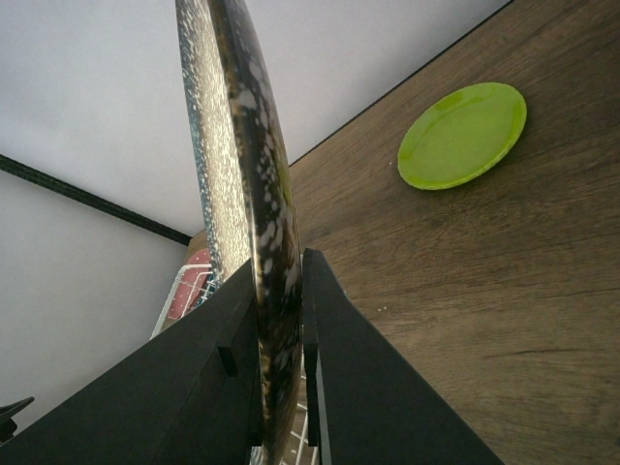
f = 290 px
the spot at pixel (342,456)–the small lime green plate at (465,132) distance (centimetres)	41.7
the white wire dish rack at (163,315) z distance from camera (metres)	0.568
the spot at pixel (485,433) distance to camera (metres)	0.233
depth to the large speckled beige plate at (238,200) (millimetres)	155
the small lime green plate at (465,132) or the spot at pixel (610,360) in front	spot at pixel (610,360)
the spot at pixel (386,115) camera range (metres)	0.509
